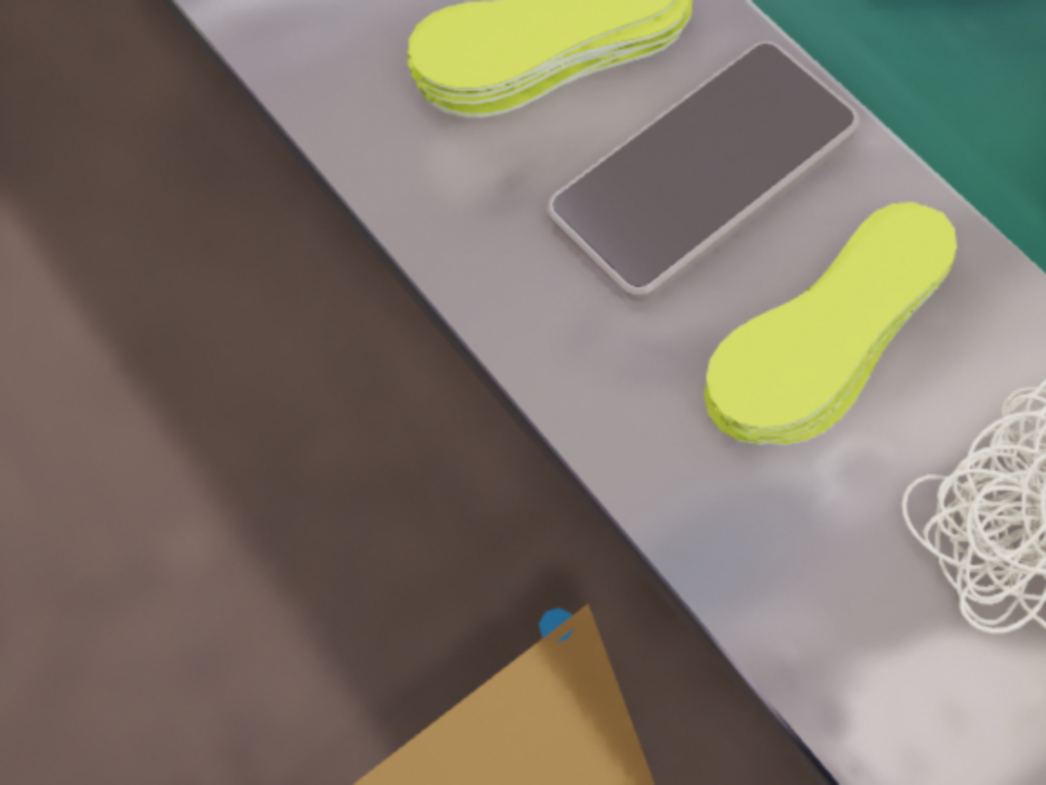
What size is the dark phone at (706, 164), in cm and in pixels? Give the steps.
Real span ≈ 16.0 cm
Edge pixels: (586, 259), (816, 78)
Span in pixels = √((816 − 586)² + (259 − 78)²) = 293 px
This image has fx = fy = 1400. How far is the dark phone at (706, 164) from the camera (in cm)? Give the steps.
Depth = focal length × real span ÷ span in pixels = 1400 × 16.0 ÷ 293 = 76.5 cm
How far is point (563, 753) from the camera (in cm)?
82.2
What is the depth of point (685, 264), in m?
0.700
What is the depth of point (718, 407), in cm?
64.9
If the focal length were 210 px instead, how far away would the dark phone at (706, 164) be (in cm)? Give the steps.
Depth = focal length × real span ÷ span in pixels = 210 × 16.0 ÷ 293 = 11.5 cm
